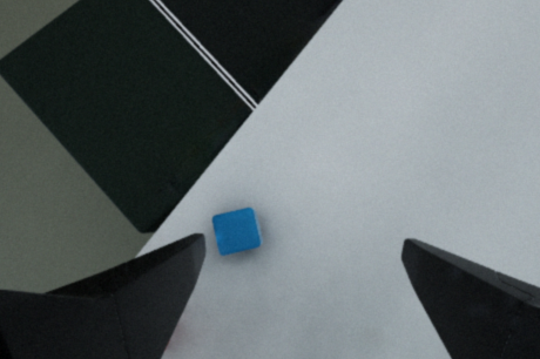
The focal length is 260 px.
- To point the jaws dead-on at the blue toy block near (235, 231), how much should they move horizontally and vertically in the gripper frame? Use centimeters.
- To line the gripper up with the blue toy block near (235, 231) in its own frame, it should move 4.0 cm left and 1.4 cm down.
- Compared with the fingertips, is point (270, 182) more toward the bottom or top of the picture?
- Point (270, 182) is nearer the top of the picture than the fingertips.
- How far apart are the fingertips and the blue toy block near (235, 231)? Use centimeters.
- The blue toy block near (235, 231) is 6.1 cm away.
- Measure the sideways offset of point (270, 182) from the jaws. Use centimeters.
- For point (270, 182): 2.0 cm left.
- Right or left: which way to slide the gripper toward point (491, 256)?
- That's right.
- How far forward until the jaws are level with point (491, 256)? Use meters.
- Around 0.065 m to go.
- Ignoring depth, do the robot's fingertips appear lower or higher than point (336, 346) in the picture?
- The robot's fingertips are higher in the picture.
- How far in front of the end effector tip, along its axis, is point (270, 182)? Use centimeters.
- About 8.3 cm, forward only.
